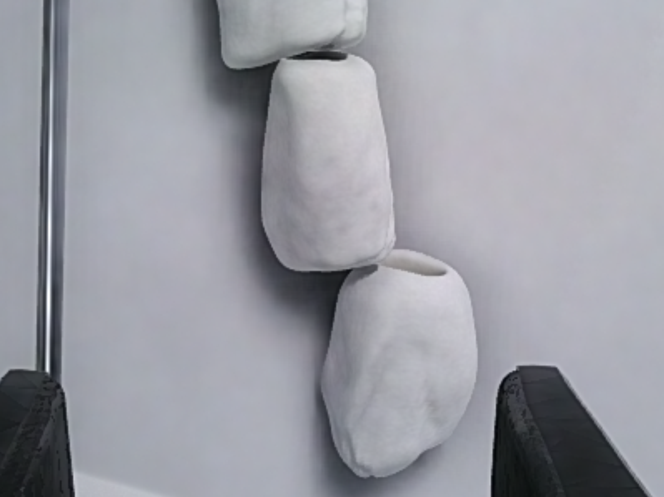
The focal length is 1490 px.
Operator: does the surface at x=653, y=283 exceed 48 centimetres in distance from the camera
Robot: No
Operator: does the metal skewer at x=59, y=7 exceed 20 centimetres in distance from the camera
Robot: No
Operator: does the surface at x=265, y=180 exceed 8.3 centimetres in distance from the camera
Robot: Yes
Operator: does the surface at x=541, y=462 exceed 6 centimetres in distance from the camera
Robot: Yes
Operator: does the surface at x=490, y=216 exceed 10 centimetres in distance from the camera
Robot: Yes
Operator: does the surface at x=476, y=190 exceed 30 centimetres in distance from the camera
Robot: No
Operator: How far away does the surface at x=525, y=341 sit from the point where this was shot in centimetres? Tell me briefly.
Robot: About 22 centimetres from the camera.
